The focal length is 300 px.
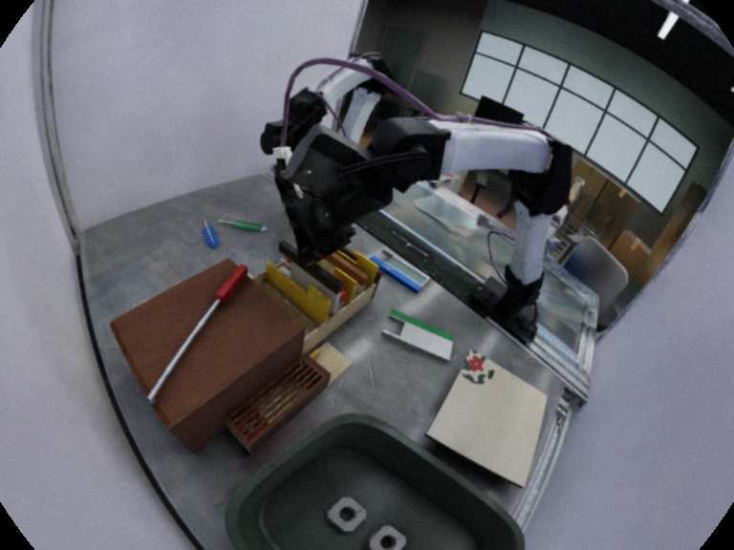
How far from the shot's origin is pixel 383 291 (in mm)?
651

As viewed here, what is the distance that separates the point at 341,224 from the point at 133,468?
498 millimetres

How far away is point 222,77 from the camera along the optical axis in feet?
2.130

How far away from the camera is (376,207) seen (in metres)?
0.330

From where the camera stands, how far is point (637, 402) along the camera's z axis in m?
0.347

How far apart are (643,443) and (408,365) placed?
1.465 ft

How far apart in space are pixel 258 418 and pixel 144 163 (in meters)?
0.743

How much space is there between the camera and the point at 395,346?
548 mm

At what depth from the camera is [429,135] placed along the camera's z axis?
278 mm

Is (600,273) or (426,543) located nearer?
(426,543)

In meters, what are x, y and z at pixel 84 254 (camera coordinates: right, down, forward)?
(-0.678, -0.049, 0.484)

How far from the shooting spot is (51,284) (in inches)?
11.91

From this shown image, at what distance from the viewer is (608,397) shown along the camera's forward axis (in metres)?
0.464

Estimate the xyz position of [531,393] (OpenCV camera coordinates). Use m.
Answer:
(0.315, 0.228, 0.477)

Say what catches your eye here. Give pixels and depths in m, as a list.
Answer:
- cream square board (479,423): 0.414 m
- light grey block (343,503): 0.305 m
- blue grey slab (396,269): 0.699 m
- green white slab (435,346): 0.554 m

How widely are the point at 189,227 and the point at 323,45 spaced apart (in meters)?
0.766

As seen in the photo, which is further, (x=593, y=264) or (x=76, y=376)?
(x=593, y=264)

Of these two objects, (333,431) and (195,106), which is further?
(195,106)
